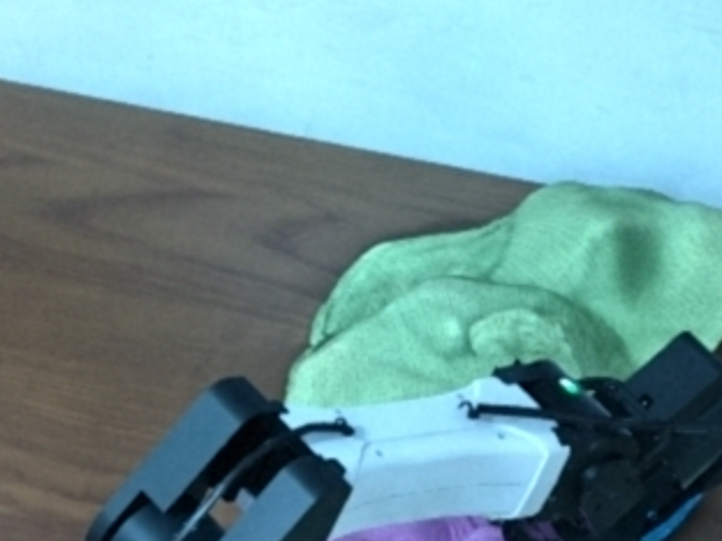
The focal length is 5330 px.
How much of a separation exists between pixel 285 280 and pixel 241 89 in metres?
0.15

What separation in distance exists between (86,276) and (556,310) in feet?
1.01

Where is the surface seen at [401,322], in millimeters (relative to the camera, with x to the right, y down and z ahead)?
(24, 31, 3189)

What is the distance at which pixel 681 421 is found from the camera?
278.5 centimetres

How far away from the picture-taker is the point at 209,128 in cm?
339.2

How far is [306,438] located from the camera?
2660mm

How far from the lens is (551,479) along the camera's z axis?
277.8cm

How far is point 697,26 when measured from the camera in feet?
10.65

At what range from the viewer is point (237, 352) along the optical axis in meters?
3.27

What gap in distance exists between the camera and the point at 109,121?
339.5cm

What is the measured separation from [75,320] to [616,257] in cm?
33.5

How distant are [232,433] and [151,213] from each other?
2.307 ft

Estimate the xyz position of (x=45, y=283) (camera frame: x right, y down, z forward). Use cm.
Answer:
(-19.6, 0.8, 330.0)

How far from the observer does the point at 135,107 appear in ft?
11.17

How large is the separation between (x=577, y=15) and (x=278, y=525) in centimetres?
72.1

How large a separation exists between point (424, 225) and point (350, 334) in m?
0.15

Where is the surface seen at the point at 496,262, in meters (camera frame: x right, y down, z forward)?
(0.083, -0.005, 3.254)

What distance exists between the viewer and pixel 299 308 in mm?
3290
